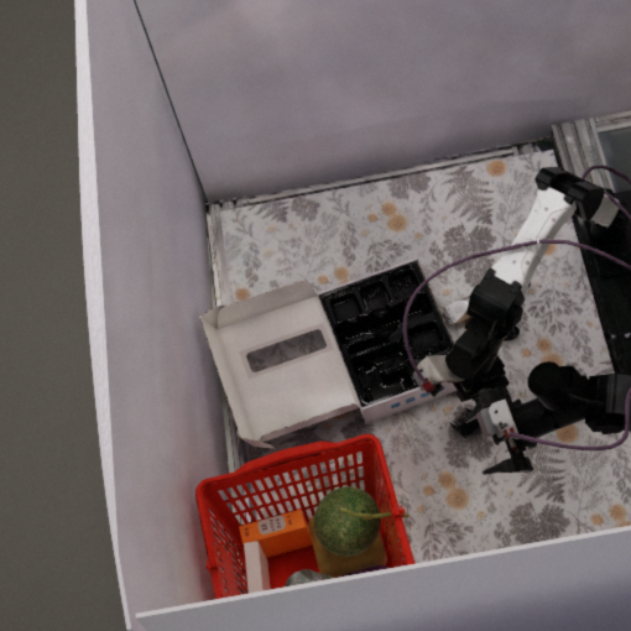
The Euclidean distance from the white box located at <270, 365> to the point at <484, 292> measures 0.51m.
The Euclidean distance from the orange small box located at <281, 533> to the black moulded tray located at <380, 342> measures 0.44m.
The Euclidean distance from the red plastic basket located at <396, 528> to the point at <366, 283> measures 0.60m.
